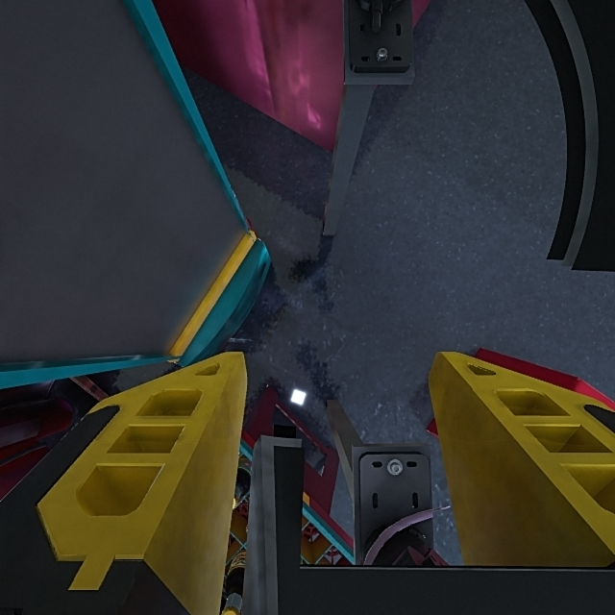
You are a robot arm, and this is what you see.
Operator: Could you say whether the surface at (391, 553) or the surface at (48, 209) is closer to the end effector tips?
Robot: surface at (391, 553)
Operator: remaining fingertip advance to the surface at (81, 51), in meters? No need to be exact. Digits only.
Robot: 0.32
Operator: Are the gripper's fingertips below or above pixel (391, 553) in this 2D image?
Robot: Above.
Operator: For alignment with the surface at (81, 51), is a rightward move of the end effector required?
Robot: No.
